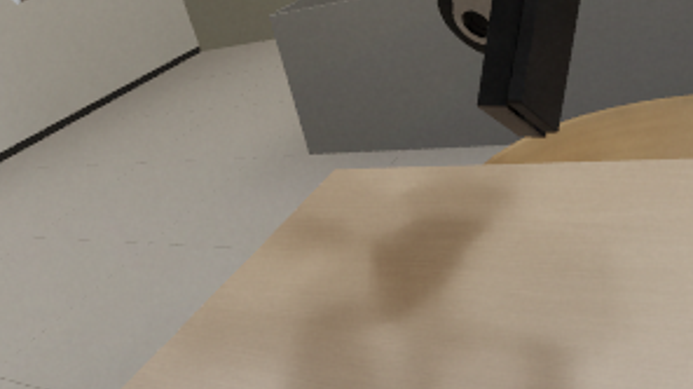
- range to pixel <591, 151>: 31.8 in
- pixel <595, 155> z-depth: 31.9 in
- farther item, pixel <455, 5> vs pixel <591, 141>: pixel <591, 141>
- pixel <481, 36> distance from viewpoint: 15.5 in
